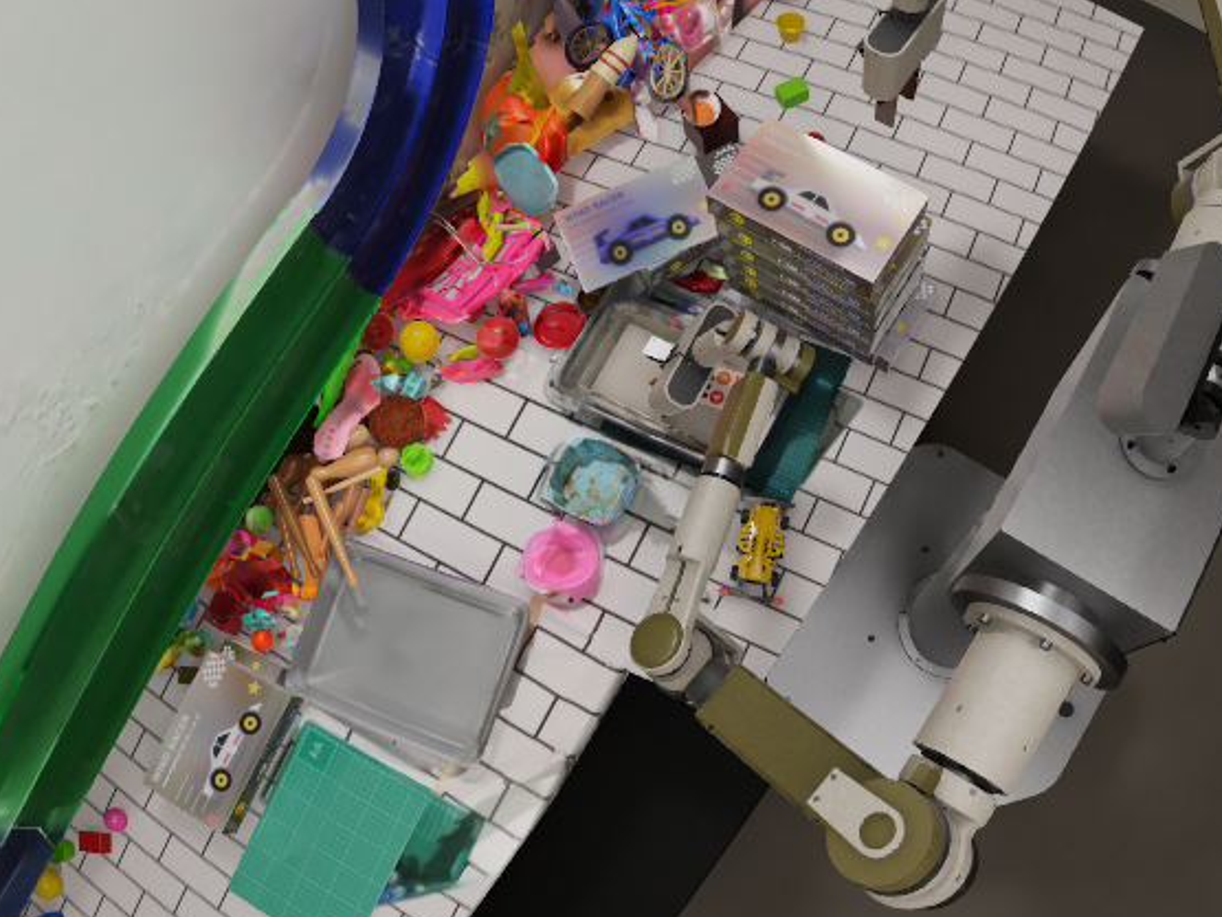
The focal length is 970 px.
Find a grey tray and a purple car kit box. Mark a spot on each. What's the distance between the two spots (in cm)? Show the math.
Grey tray: pixel (451, 641), depth ≈ 132.3 cm
Purple car kit box: pixel (671, 221), depth ≈ 140.8 cm
Gap across the image ≈ 68.0 cm
Depth gap = 140.8 - 132.3 = 8.5 cm
Total distance = √(gap across the image² + depth gap²) = √(68.0² + 8.5²) = 68.5 cm
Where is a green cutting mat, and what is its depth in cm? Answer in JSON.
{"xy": [304, 871], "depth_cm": 120.2}
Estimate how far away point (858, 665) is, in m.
1.619
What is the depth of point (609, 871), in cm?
147.8
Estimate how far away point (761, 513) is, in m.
1.341
